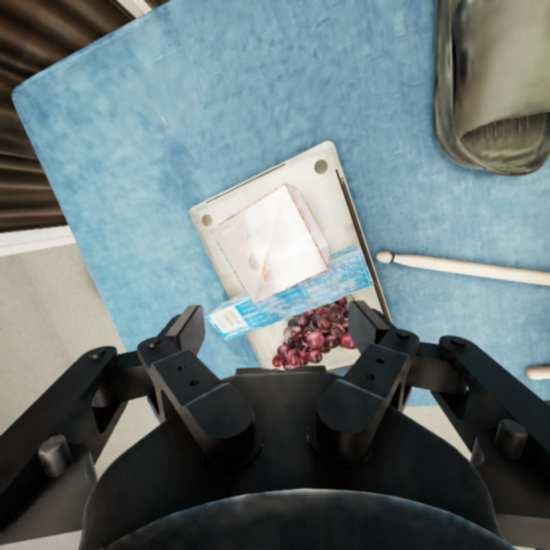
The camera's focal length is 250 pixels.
the wooden drumstick at pixel (x=540, y=276) farther than the point at (x=489, y=106) by: 6 centimetres
measured depth of the transparent pinkish box at pixel (x=290, y=237): 22 centimetres
camera-to-point at (x=271, y=177) distance: 31 centimetres
